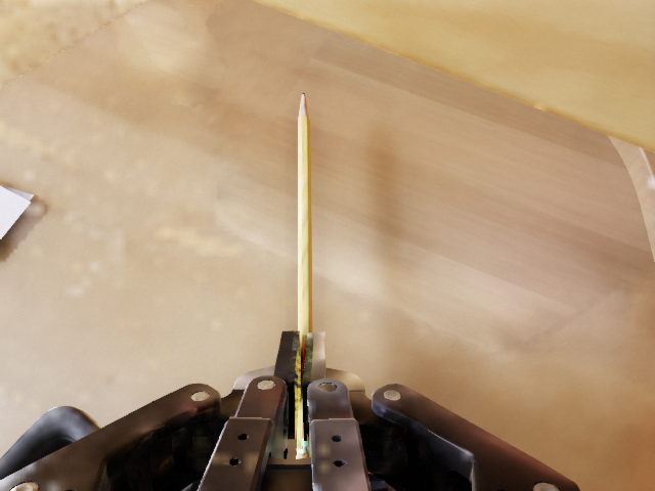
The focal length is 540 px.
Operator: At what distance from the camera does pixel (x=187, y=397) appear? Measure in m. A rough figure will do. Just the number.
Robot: 0.15
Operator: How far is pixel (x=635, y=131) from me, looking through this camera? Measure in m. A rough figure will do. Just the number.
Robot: 0.10
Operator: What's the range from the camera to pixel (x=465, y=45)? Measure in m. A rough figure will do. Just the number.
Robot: 0.10
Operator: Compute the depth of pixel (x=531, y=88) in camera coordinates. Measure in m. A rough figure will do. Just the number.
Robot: 0.10
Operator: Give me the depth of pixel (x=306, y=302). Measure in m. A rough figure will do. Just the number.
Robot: 0.21
